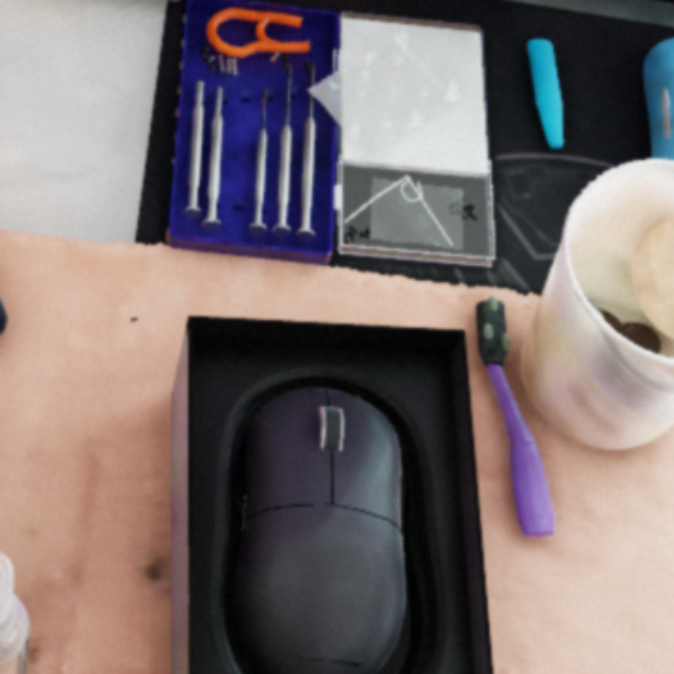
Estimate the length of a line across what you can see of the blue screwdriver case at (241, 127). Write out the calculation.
Real size ≈ 7.3 cm
Opposite edges: (175, 122), (336, 135)
Size in pixels = √((336 - 175)² + (135 - 122)²) = 162 px
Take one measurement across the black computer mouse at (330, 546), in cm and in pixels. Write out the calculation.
Real size ≈ 6.1 cm
Opposite edges: (239, 546), (404, 546)
Size in pixels = 404 - 239 = 165 px
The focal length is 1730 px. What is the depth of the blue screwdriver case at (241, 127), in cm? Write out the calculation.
Distance from the camera = focal length · real size / size in pixels = 1730 · 7.3 / 162 = 78.0 cm
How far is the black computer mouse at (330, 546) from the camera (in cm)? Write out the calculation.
Distance from the camera = focal length · real size / size in pixels = 1730 · 6.1 / 165 = 64.0 cm
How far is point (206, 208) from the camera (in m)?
0.763
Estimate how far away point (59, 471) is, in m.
0.698
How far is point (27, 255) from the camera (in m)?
0.740
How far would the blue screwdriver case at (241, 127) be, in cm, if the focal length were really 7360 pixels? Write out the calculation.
Distance from the camera = focal length · real size / size in pixels = 7360 · 7.3 / 162 = 331.7 cm
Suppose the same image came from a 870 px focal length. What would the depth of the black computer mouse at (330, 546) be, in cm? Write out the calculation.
Distance from the camera = focal length · real size / size in pixels = 870 · 6.1 / 165 = 32.2 cm
